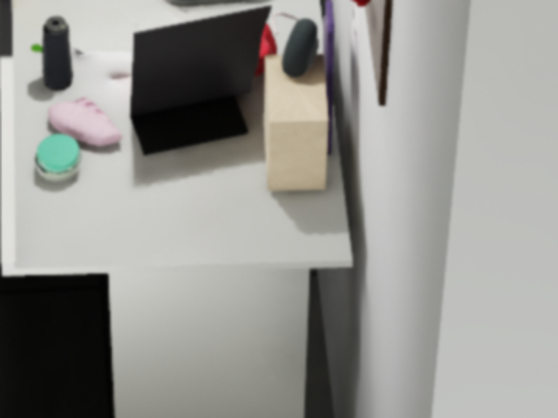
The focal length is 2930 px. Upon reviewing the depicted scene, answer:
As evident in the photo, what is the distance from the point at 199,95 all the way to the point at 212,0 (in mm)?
225

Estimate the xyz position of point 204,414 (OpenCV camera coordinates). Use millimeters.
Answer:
(-118, 325, 4625)

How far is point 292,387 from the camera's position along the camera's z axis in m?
4.583

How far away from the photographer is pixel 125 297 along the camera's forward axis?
14.421 ft

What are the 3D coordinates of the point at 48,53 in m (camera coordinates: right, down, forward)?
(-0.355, -0.240, 4.509)

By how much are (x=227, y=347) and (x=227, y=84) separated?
0.406 m

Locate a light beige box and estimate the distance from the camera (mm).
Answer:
[297, 129], 4338 mm

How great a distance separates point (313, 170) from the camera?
4408 mm

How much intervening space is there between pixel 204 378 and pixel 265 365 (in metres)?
0.098

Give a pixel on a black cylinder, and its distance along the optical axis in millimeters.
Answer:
[55,41], 4485 millimeters

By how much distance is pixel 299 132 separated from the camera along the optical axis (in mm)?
4344

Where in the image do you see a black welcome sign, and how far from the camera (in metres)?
(171, 107), 4.542 metres

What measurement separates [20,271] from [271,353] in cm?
43.2

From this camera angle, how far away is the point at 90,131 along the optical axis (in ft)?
14.674

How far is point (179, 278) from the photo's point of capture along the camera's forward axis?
4.368 metres

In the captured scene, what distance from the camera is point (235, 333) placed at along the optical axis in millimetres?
4473

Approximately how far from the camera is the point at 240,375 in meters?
4.553
